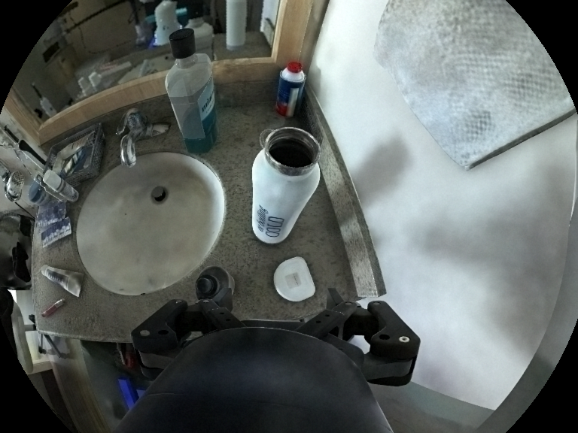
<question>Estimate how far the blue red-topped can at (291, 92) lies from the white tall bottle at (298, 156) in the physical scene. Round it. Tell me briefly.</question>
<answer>approx 12 inches</answer>
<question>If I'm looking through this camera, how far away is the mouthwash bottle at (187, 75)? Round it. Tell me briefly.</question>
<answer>Somewhere near 11 inches.</answer>
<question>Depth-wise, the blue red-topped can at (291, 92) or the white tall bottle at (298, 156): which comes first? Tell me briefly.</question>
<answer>the white tall bottle</answer>
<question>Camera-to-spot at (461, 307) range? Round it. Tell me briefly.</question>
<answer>About 7 inches.</answer>
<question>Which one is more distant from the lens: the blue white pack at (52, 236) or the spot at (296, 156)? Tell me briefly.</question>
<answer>The blue white pack at (52, 236) is deeper.</answer>
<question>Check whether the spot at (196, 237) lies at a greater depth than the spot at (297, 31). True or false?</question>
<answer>true</answer>
